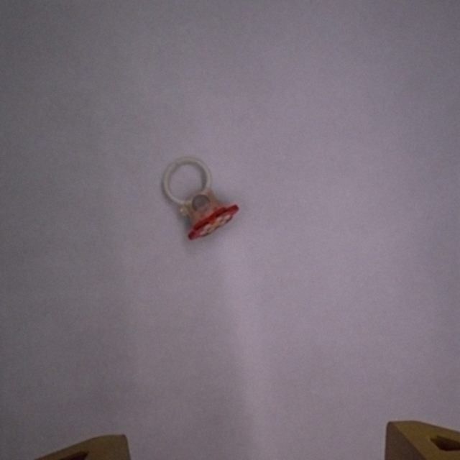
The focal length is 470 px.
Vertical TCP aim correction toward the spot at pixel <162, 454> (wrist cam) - Down
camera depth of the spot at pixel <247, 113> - 8.0 inches
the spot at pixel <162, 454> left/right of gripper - Left
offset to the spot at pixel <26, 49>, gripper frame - Left by 3.7 inches, up by 3.0 inches, forward by 5.9 inches
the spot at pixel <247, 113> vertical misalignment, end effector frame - Up by 1.9 inches
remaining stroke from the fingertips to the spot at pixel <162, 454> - 3.6 inches
